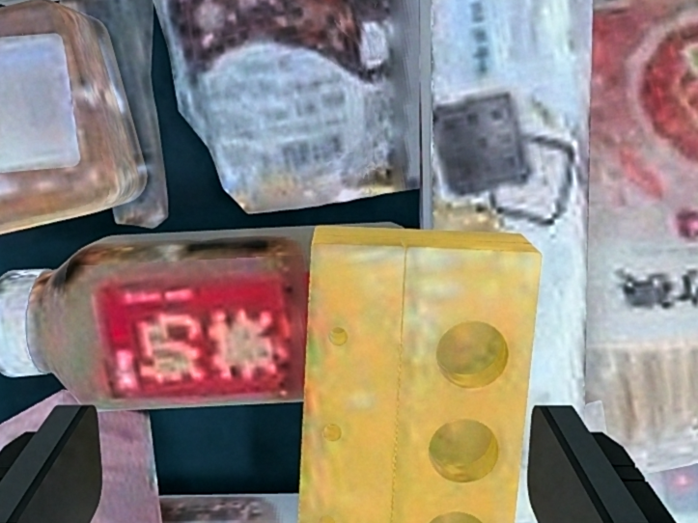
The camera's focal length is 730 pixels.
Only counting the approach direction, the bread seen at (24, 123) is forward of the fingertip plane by 11.0 centimeters.
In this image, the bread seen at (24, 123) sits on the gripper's left.
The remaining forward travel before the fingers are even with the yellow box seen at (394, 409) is 6.8 centimeters.
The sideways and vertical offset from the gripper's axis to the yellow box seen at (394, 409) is 2.3 centimeters right and 3.4 centimeters down.
